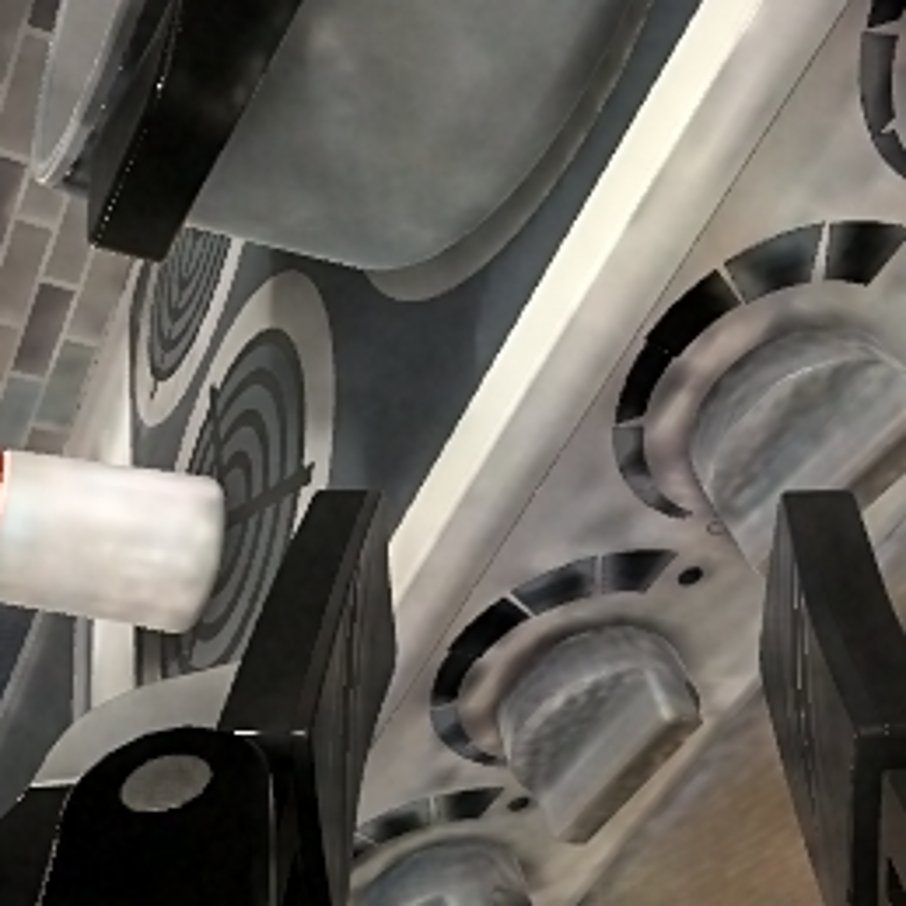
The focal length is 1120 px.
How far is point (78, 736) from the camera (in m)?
0.08
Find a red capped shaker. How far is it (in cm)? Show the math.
Position in the image: (22, 547)
Edge pixels: (53, 611), (75, 458)
Span in pixels = sqrt((75 - 53)**2 + (611 - 458)**2) = 155 px
Physical span ~ 3.2 cm
Distance = focal length * physical span / span in pixels = 1120 * 3.2 / 155 = 23.1 cm
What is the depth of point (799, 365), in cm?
17.3
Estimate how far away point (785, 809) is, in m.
0.29
